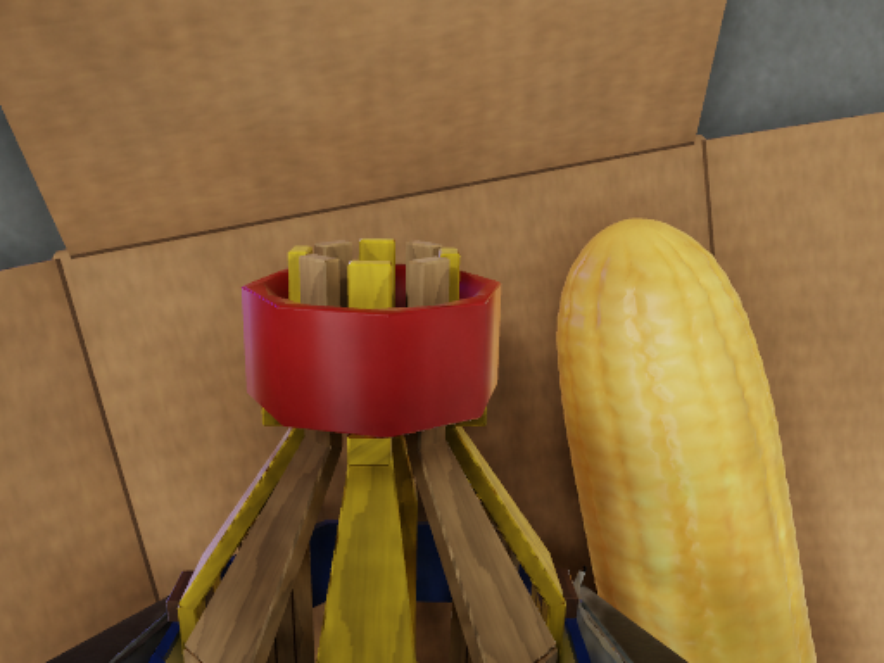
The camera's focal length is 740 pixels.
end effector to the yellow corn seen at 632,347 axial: 0.009 meters.
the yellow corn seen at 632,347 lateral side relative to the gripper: Right.
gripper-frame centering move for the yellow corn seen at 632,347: Right by 0.042 meters, then up by 0.044 meters.
